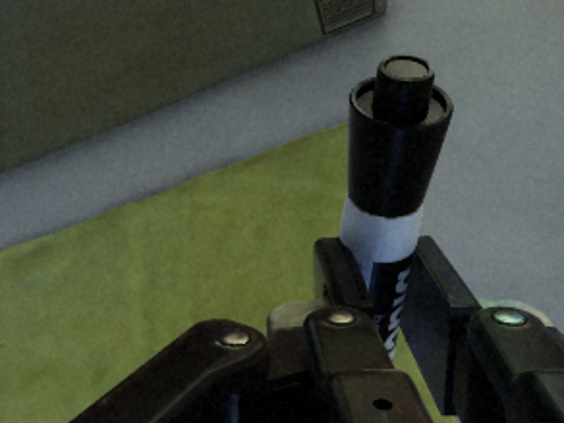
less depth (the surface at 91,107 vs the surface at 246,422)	The surface at 246,422.
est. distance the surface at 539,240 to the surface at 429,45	14.3 cm.
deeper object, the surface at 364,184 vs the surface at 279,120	The surface at 279,120.
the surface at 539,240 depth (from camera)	46.9 cm.
